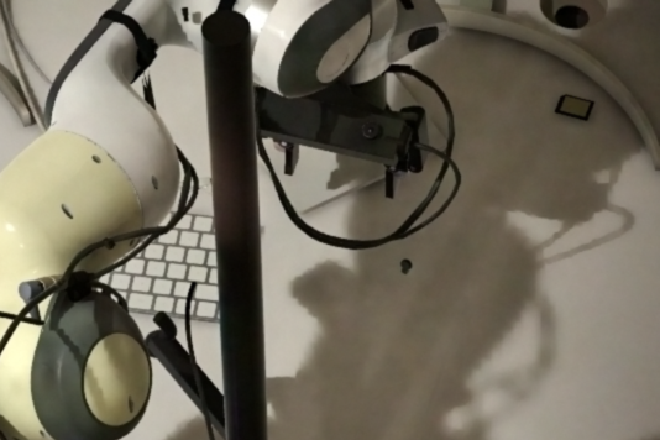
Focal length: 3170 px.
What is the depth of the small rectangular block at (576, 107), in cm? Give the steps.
Real size ≈ 3.2 cm
Opposite edges: (557, 102), (590, 111)
Size in the image = √((590 − 557)² + (111 − 102)²) = 34 px
Depth = focal length × real size ÷ size in the image = 3170 × 3.2 ÷ 34 = 298.4 cm
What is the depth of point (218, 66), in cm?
207.2
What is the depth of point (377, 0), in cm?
260.0
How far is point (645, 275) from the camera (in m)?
2.832
